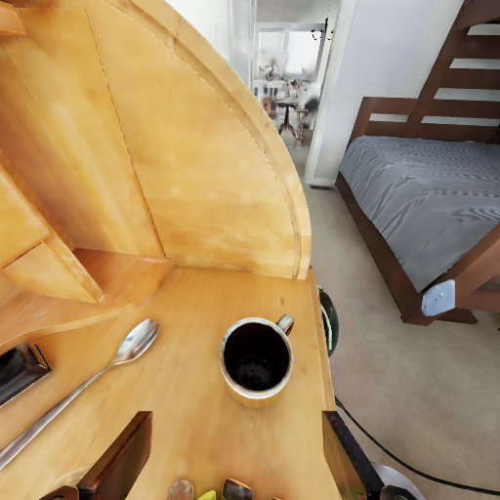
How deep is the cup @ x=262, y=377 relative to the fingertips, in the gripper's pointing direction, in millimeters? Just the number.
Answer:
142
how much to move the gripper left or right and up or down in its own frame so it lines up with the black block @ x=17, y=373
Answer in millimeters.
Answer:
left 263, then down 37
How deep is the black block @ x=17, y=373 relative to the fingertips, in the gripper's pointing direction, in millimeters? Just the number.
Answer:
117
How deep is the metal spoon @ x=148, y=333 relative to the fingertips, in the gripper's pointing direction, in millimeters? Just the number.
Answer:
174
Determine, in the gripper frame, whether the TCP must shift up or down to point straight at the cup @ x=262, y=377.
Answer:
down
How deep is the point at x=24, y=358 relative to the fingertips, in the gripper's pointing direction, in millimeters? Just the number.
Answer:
125
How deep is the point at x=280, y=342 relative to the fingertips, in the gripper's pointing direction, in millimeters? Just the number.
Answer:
107
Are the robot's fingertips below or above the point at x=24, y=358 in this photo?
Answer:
below
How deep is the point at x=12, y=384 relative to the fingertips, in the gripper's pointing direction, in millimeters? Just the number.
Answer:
114
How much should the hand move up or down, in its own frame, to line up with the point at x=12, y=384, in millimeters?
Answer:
down 47
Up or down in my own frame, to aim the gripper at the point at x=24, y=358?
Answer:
down
